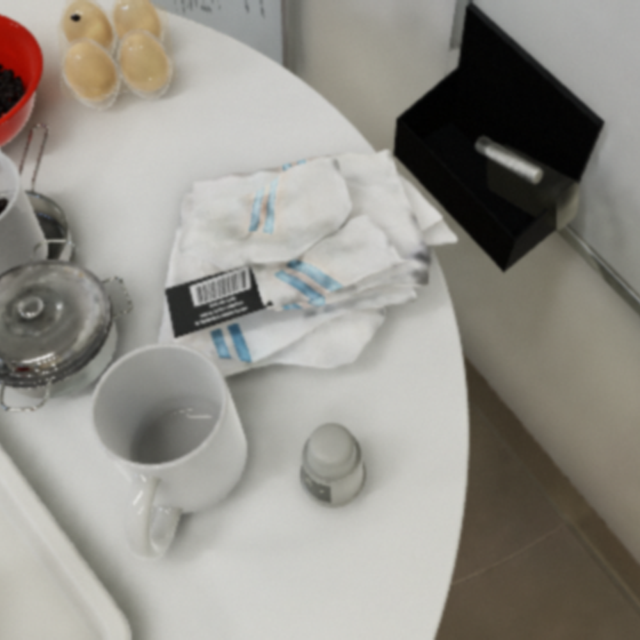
the white mug at (185, 434) grasp width (meters):
0.085
estimated 3D distance, the black tag at (205, 303) to the white mug at (185, 434) (meters):
0.094
measured depth of the translucent plastic cup at (2, 249) (meters):
0.548
the white mug at (185, 434) distance to camera (meters):
0.530
